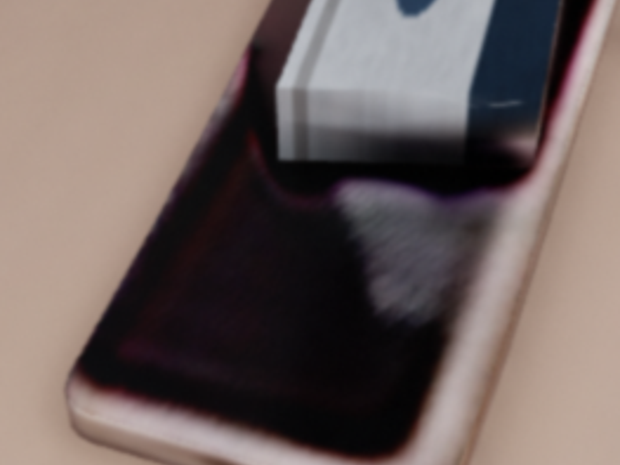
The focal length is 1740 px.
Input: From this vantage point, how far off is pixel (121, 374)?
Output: 32.9 centimetres
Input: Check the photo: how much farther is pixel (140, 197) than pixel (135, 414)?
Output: 5.3 centimetres
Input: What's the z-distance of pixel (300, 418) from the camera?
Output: 32.1 centimetres
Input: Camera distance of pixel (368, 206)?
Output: 35.9 centimetres
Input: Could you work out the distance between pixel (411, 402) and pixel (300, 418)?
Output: 2.1 centimetres
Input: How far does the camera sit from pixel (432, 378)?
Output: 32.7 centimetres
